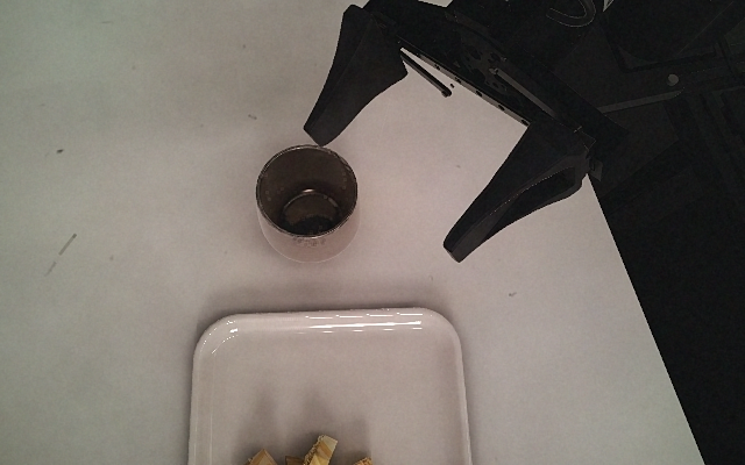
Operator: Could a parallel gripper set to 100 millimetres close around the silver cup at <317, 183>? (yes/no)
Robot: yes
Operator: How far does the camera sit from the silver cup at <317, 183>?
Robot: 414 millimetres
